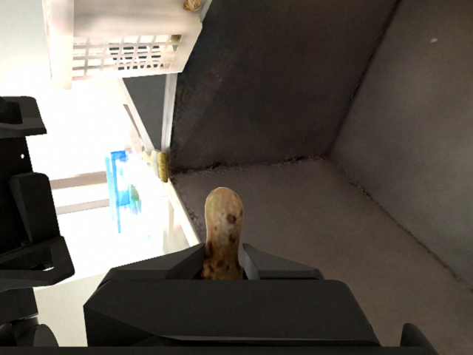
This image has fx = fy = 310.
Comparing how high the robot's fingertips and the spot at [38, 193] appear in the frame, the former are lower.
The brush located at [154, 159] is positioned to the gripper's left.
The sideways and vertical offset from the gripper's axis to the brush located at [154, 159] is 0.146 meters left and 0.040 meters down.
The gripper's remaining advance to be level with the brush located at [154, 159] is 0.421 meters.
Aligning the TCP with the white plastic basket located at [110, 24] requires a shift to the left.
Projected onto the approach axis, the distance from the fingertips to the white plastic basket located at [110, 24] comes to 0.211 meters.
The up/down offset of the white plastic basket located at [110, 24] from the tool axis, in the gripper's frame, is 0.151 meters up.
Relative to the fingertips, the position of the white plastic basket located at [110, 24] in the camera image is higher.
